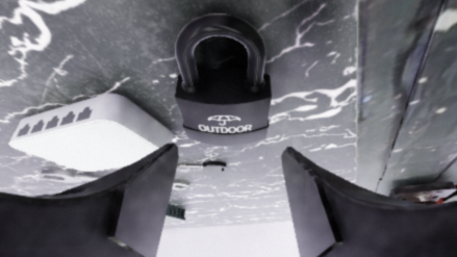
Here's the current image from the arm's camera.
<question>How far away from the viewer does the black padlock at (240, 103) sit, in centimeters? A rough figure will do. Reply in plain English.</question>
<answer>The depth of the black padlock at (240, 103) is 12 cm.</answer>
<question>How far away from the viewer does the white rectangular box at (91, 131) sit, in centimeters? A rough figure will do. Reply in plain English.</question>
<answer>The depth of the white rectangular box at (91, 131) is 16 cm.</answer>
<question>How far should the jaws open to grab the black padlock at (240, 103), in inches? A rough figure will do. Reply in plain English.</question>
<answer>The black padlock at (240, 103) is approximately 2 in in width.</answer>
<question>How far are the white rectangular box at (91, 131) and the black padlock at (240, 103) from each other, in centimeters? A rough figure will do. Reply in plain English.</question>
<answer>The distance of the white rectangular box at (91, 131) from the black padlock at (240, 103) is about 11 cm.</answer>
